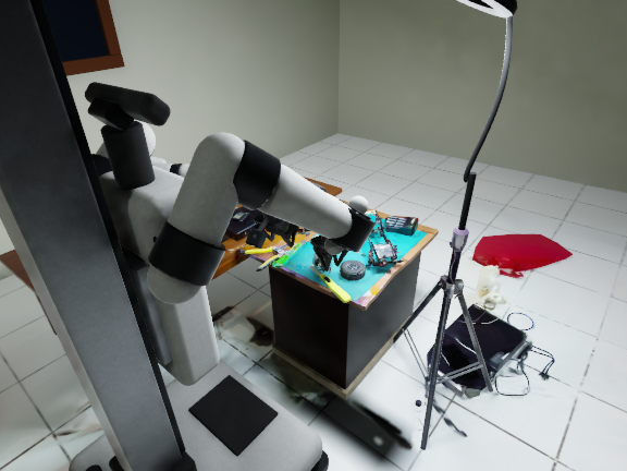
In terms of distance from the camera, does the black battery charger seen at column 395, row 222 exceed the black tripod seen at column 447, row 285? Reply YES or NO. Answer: YES
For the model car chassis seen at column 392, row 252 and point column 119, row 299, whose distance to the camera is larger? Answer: the model car chassis seen at column 392, row 252
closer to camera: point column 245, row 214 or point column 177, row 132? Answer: point column 245, row 214
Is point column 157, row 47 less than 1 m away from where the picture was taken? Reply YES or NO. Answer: NO
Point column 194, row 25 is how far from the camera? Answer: 2.28 m
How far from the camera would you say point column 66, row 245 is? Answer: 0.53 m
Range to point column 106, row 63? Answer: 1.94 m
